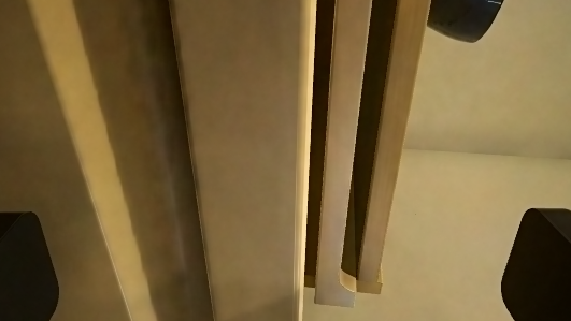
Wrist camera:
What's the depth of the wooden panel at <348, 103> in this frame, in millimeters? ~297 millimeters.
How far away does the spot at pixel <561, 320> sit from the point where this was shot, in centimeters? ~6.8 centimeters.
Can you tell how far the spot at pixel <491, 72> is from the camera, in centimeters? ~86.4 centimeters.
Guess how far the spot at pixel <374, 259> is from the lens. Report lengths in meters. ~0.404 meters.
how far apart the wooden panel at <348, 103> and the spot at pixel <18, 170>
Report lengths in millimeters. ~234 millimeters.
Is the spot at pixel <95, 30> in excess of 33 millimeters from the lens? Yep.
